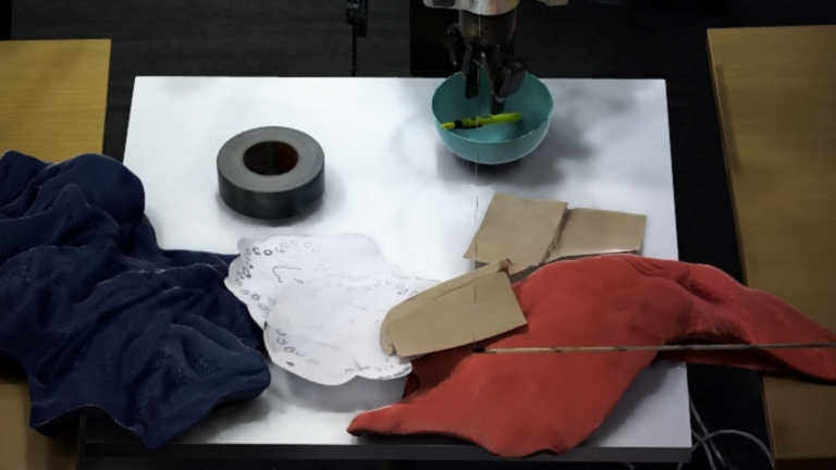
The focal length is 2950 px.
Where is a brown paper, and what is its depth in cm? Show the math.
Pixel: (418, 323)
Opposite edges: (380, 342), (513, 291)
Apparent span = √((513 − 380)² + (342 − 291)²) = 142 px
Actual span ≈ 18.2 cm
Depth = focal length × actual span ÷ apparent span = 2950 × 18.2 ÷ 142 = 378.1 cm
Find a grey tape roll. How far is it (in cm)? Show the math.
Pixel: (299, 157)
Opposite edges: (217, 172), (325, 172)
Apparent span = 325 − 217 = 108 px
Actual span ≈ 14.6 cm
Depth = focal length × actual span ÷ apparent span = 2950 × 14.6 ÷ 108 = 398.8 cm
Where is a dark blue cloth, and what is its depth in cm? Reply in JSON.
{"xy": [121, 301], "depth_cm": 375.8}
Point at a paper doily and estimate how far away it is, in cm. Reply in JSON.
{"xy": [320, 349], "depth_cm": 374.8}
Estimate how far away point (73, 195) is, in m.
3.856
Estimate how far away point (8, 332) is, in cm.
372.8
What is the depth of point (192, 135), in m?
4.132
